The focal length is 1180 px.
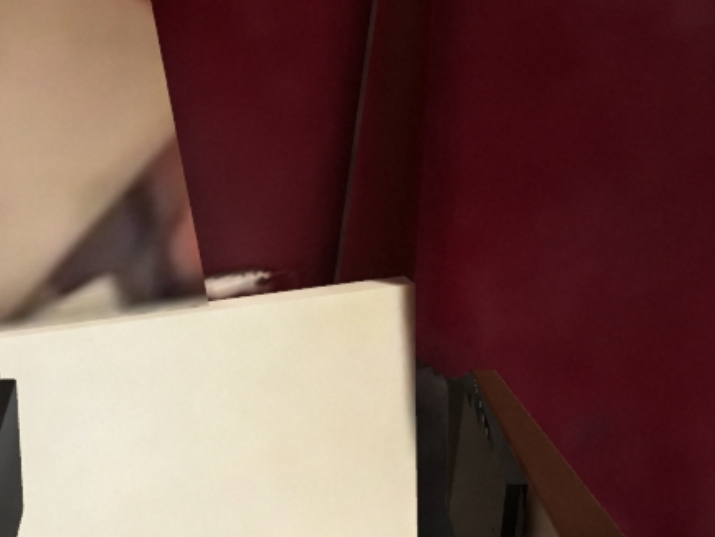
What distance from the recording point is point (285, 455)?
9.30 inches

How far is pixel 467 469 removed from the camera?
0.191m

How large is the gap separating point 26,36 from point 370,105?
8.3 cm

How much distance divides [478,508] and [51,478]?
0.296 feet

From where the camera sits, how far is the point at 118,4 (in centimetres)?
21.6

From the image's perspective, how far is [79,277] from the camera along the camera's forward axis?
0.736 ft

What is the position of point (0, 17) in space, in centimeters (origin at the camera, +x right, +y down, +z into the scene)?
(-6.6, -4.7, 21.2)

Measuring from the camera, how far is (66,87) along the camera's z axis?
0.712 ft

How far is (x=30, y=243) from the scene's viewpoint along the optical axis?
0.726 ft

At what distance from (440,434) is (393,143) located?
68 mm

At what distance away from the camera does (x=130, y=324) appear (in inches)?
8.81

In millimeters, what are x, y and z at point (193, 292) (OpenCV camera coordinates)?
(-32, 5, 230)

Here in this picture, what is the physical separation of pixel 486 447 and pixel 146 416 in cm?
7.9

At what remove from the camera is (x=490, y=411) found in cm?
18.5

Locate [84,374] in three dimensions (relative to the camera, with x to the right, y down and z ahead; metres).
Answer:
(-0.053, 0.021, 0.224)

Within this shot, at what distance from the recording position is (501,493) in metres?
0.168
